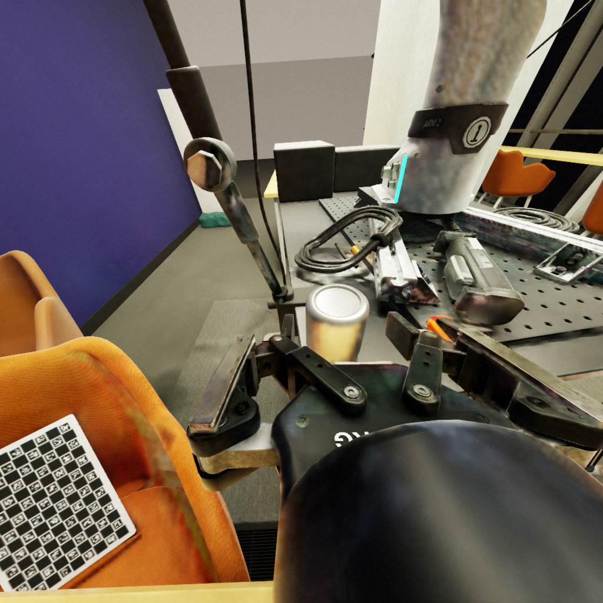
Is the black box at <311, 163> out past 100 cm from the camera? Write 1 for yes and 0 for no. 0
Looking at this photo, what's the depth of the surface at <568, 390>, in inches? Roughly 2.7 in.
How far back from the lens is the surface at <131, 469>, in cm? About 49.9 cm from the camera.
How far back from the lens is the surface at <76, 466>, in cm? Looks like 41.1 cm.
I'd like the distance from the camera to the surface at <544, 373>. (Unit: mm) About 77 mm.
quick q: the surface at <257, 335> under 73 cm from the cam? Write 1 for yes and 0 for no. 0
